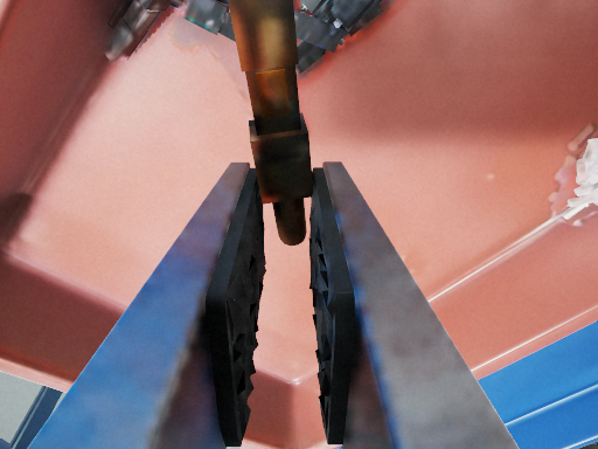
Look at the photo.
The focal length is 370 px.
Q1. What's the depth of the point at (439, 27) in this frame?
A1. Approximately 5.7 inches

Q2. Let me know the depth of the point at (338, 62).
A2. Approximately 5.9 inches

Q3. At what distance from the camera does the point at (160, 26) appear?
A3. Approximately 5.5 inches

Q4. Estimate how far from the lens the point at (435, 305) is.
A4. Approximately 9.4 inches

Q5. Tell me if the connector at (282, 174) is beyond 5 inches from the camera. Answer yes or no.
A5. No

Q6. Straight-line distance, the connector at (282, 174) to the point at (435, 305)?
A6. Approximately 8.0 inches

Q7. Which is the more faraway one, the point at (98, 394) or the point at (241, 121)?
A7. The point at (241, 121)

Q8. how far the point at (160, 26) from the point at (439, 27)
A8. Approximately 4.2 inches

